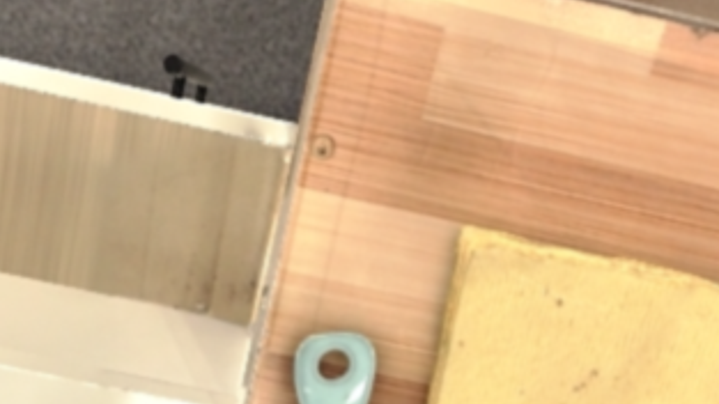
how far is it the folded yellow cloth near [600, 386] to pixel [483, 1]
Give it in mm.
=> 139
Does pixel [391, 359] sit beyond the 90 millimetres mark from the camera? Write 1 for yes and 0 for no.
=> 1
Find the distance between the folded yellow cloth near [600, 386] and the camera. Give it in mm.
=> 202
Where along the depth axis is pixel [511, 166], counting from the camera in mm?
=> 194
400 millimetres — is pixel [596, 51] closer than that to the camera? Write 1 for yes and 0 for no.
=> 1
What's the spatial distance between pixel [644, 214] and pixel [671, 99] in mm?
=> 39
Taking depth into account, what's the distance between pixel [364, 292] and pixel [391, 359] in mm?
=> 27
